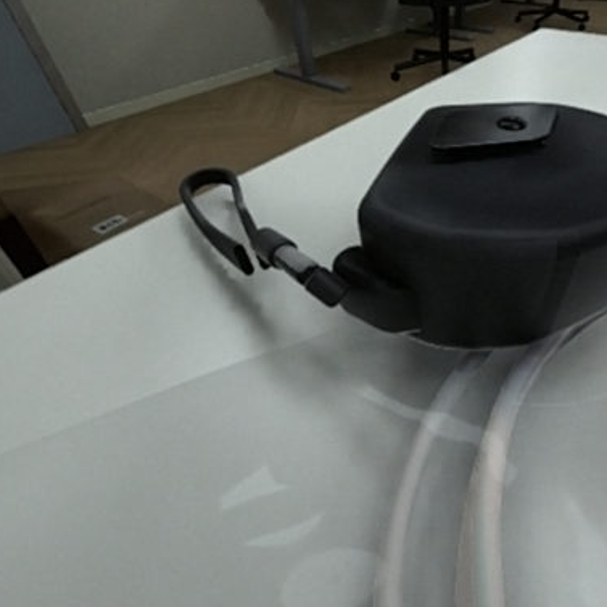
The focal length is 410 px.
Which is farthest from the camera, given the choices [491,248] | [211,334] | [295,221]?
[295,221]

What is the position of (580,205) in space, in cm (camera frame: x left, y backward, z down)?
(-4.2, -5.2, -1.4)

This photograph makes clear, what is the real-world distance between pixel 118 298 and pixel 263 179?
0.057 m

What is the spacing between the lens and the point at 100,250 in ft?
0.446

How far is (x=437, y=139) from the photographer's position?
2.63 inches

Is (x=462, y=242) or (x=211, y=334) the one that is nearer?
(x=462, y=242)

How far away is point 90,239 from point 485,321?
1.568 meters

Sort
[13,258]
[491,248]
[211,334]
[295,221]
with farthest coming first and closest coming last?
1. [13,258]
2. [295,221]
3. [211,334]
4. [491,248]

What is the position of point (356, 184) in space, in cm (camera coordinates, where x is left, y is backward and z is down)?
(-1.8, -13.6, -4.1)

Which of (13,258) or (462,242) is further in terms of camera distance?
(13,258)

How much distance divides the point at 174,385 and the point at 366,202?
55 millimetres

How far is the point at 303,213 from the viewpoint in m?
0.130

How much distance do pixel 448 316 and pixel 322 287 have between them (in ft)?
0.068

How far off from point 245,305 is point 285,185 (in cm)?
5.3

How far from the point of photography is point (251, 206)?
0.137 metres

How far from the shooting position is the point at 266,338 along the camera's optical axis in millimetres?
100

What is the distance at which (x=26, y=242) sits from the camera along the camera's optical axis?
1.220 meters

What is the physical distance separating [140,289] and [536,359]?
0.314 feet

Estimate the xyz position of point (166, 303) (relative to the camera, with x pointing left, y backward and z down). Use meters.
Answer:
(0.029, -0.115, -0.003)

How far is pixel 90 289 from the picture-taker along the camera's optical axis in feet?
0.409

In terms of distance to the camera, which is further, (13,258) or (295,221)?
(13,258)

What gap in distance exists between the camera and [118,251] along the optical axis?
134 millimetres

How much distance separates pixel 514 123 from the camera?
0.064m
